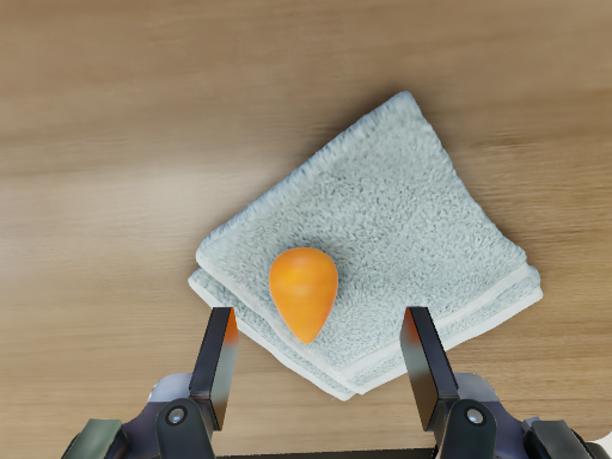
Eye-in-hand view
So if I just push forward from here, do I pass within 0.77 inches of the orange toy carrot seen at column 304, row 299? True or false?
False
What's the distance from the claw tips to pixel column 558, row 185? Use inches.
6.9 inches
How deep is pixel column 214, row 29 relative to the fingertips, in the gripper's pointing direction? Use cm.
10.6 centimetres
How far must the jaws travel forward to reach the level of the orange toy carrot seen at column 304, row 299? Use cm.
4.2 centimetres
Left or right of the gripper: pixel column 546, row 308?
Right
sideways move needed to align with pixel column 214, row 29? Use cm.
5.3 centimetres to the left
